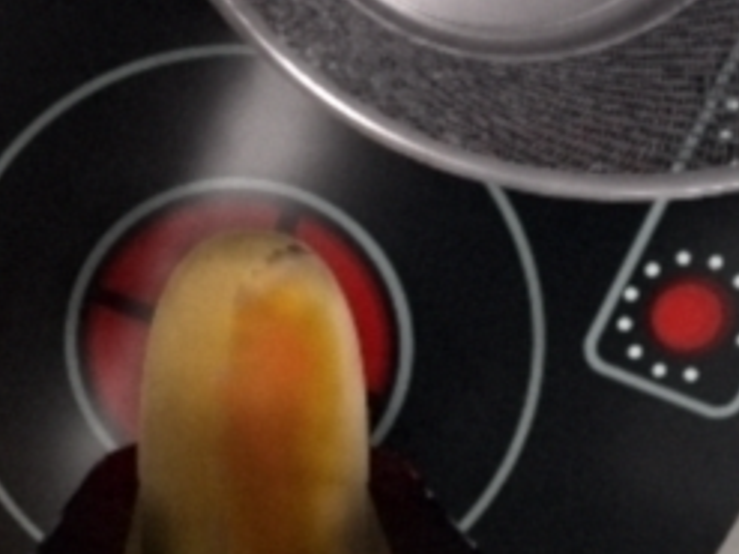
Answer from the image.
Operator: Range to the spot at pixel 198,513?
Robot: 10.5 cm.
Operator: Depth of the spot at pixel 366,169 from the viewer?
Robot: 13.9 cm.
Operator: How far back from the lens is the spot at pixel 231,348?
Robot: 9.8 cm.
Operator: Report the point-to-point distance between the spot at pixel 513,537 and the spot at pixel 525,429.
Robot: 2.3 cm.
Operator: What's the as-the-crow-flies distance from the spot at pixel 366,169 to the spot at pixel 725,531?
Robot: 10.3 cm.
Operator: How far off is the spot at pixel 525,429 from whoever took this picture?
Robot: 16.0 cm.
Operator: Please tell me the depth of the spot at pixel 725,531 as seen from the camera.
Robot: 17.2 cm.
Operator: which one is more distant the spot at pixel 513,537 or the spot at pixel 662,10
Robot: The spot at pixel 513,537.
